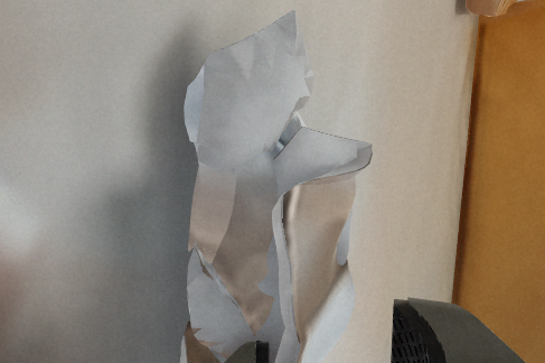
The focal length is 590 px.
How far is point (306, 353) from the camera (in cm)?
13.2
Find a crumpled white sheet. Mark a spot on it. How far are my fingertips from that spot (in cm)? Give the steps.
Where the fingertips would meet: pixel (331, 353), depth: about 13.0 cm
Crumpled white sheet: pixel (237, 297), depth: about 13.5 cm
Forward = object depth - fingertip depth = 13.5 - 13.0 = 0.5 cm
Right of the fingertips: about -2.2 cm
Down from the fingertips: about -1.1 cm
Straight-line distance = sqrt(forward^2 + right^2 + down^2) = sqrt(0.5^2 + (-2.2)^2 + (-1.1)^2) = 2.5 cm
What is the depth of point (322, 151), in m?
0.13
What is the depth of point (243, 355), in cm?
11.4
